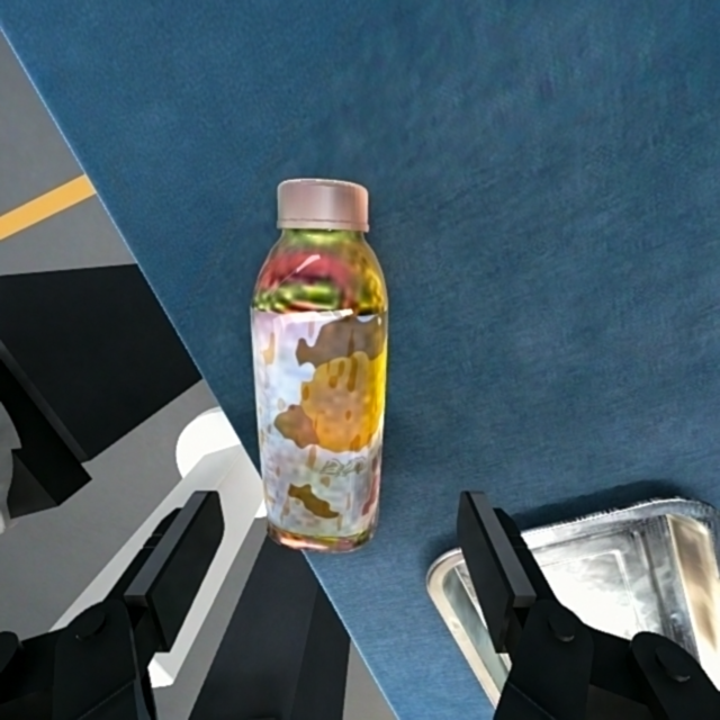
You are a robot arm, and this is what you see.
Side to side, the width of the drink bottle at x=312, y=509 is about 0.056 meters.
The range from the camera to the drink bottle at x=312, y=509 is 0.150 meters.
